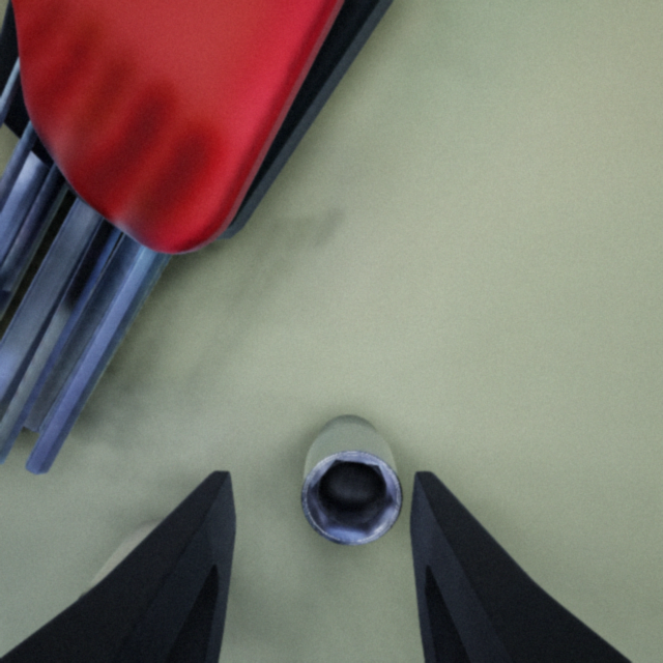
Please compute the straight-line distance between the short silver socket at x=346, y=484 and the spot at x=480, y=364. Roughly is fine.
4 centimetres

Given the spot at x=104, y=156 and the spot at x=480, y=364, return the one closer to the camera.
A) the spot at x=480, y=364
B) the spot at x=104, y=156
B

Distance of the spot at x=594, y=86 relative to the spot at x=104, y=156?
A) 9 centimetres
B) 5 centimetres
A

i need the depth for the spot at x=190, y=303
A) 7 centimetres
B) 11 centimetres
B

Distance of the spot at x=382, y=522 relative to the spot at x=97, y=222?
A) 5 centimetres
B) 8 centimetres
B

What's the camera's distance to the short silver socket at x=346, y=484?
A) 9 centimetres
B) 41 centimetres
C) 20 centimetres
A

